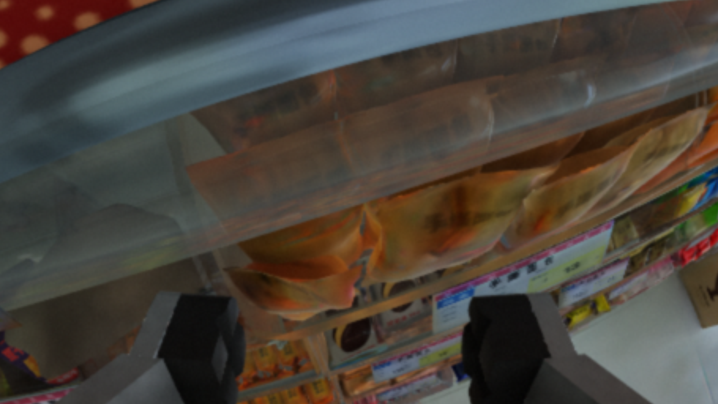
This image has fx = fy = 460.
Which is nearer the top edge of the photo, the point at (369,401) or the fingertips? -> The fingertips.
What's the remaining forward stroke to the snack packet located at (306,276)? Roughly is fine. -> Around 0.06 m.
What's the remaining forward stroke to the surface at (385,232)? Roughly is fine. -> Around 0.08 m.
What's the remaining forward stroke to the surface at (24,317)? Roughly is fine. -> Around 0.11 m.
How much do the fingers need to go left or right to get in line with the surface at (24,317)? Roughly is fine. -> 0.23 m left.
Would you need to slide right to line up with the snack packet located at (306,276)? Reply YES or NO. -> NO.
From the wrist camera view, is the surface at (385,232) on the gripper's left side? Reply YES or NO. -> NO.
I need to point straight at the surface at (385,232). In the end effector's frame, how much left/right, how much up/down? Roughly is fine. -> 0.01 m right / 0.04 m down.
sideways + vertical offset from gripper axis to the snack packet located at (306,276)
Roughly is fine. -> 0.02 m left / 0.04 m down.
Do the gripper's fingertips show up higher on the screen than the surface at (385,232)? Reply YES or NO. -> NO.
